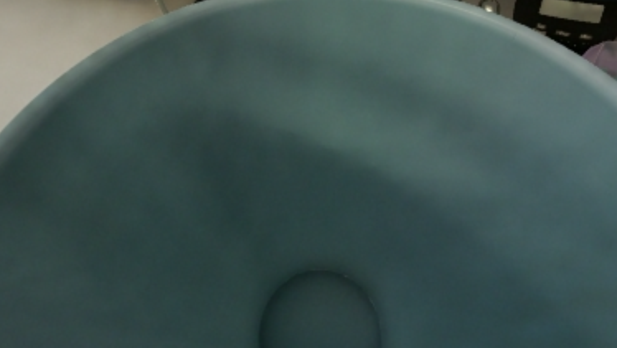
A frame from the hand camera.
**Tell me the distance from the camera to the spot at (469, 264). Report lengths in cm. Return JSON.**
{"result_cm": 8.4}

**Please compute the straight-line distance between the spot at (129, 253) and the spot at (469, 264). Report lengths in cm. Return JSON.**
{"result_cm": 7.6}

**Estimate the distance that separates the spot at (235, 99) and the spot at (426, 55). Report lengths in cm. Return JSON.**
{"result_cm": 4.0}

